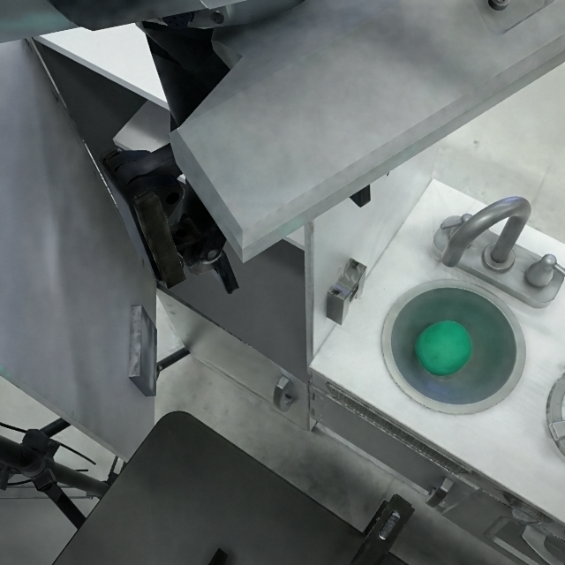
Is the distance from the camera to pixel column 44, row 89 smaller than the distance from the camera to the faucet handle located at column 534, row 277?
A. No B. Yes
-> B
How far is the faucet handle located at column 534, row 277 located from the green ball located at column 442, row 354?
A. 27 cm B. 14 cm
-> B
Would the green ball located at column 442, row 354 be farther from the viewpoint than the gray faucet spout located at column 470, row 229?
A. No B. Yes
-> B
